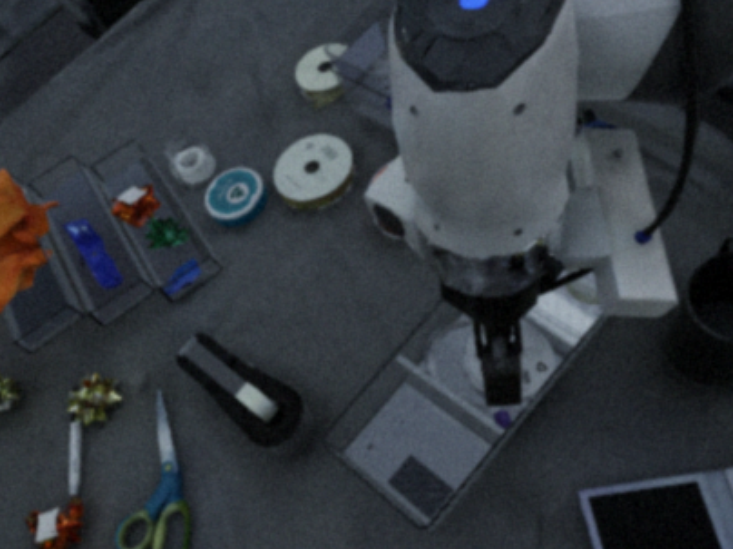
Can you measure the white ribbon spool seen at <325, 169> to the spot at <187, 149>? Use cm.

20.7

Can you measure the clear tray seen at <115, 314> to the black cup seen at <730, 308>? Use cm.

61.8

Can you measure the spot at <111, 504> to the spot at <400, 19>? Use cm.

56.6

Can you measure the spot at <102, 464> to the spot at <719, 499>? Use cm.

60.1

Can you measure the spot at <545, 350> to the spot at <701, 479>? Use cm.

16.4

